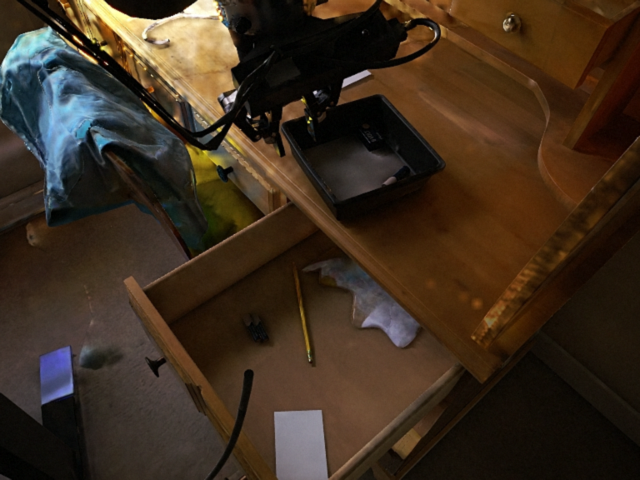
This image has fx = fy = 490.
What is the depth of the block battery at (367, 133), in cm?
77.5
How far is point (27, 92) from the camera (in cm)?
75.3
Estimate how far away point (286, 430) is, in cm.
63.8
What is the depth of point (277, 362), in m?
0.693
